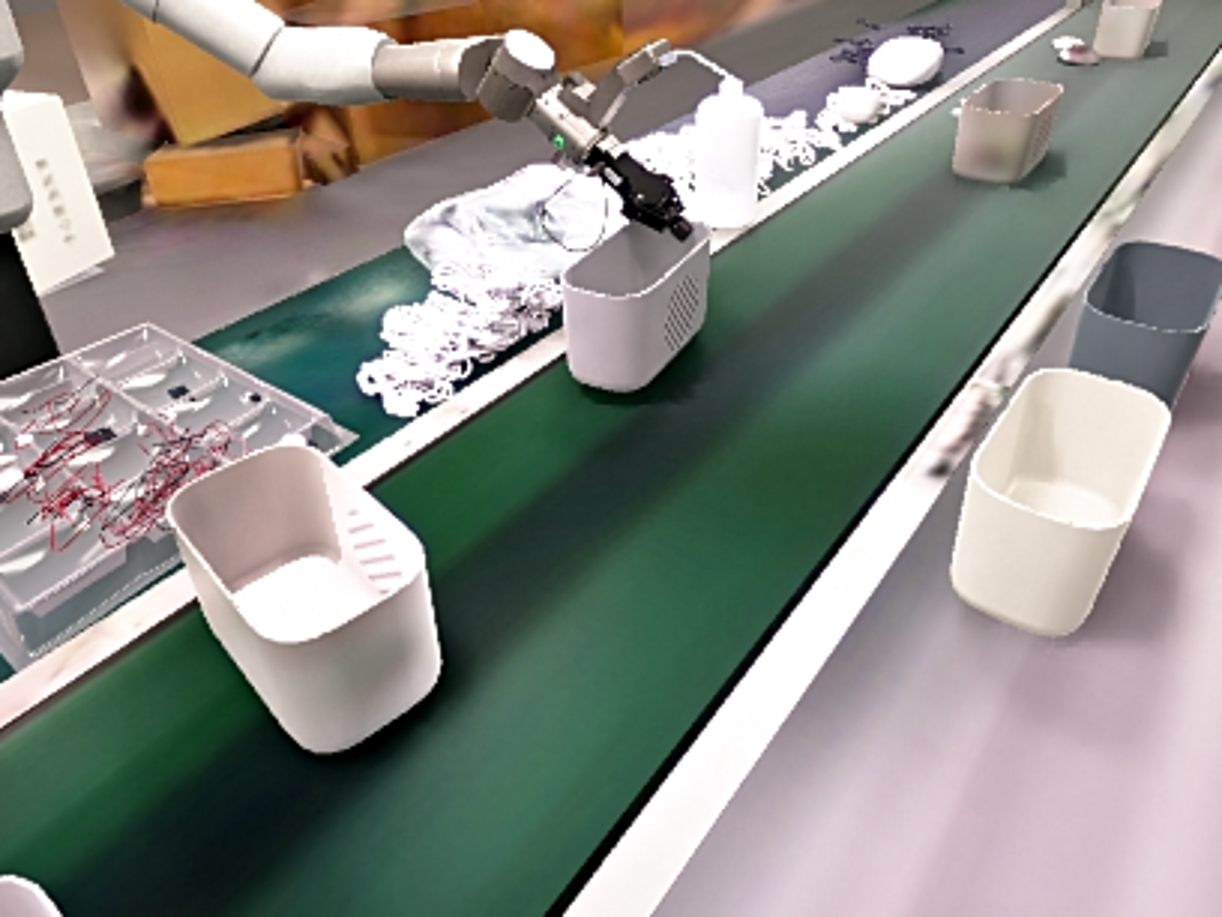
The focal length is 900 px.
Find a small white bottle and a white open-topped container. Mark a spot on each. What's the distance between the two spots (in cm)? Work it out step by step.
Small white bottle: at (723, 163), depth ≈ 126.6 cm
White open-topped container: at (250, 546), depth ≈ 73.1 cm
Gap across the image ≈ 63.7 cm
Depth gap = 126.6 - 73.1 = 53.5 cm
Straight-line distance = sqrt(gap across the image^2 + depth gap^2) = sqrt(63.7^2 + 53.5^2) = 83.2 cm
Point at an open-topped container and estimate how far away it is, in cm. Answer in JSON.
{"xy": [615, 340], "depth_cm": 89.2}
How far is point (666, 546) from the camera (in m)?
0.765
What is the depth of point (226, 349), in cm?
106.7
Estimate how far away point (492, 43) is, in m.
1.058
